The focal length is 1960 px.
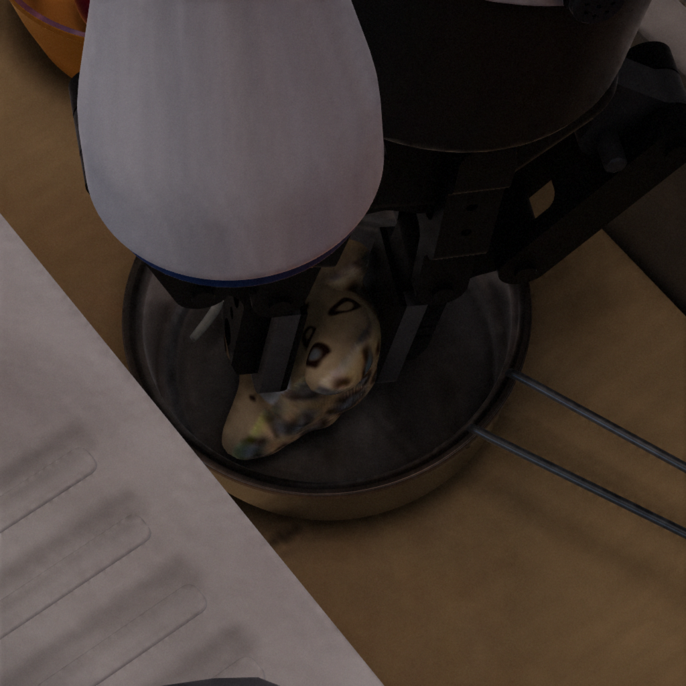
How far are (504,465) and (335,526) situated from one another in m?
0.04

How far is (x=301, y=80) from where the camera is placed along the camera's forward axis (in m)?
0.21

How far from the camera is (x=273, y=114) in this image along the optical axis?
0.684 ft

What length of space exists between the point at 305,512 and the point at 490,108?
153mm

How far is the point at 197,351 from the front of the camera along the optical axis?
496mm

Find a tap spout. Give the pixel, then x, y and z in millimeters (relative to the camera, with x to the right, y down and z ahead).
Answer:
(230, 135), at (-12, -22, 209)

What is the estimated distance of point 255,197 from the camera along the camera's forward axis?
21.5 centimetres

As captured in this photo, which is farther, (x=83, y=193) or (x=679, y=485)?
(x=83, y=193)

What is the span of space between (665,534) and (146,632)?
15.9 cm

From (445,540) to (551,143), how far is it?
4.51 inches

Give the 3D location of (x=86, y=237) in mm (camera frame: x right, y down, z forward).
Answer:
(-67, -28, 514)

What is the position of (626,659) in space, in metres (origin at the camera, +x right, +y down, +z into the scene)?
(0.066, 0.073, 0.454)

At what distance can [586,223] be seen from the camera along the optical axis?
0.43 m

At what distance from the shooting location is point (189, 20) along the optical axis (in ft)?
0.65

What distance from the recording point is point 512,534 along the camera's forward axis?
1.543 ft

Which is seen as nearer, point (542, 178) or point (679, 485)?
point (542, 178)

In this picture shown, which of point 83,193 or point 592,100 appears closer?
point 592,100

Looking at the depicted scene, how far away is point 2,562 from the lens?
363 millimetres
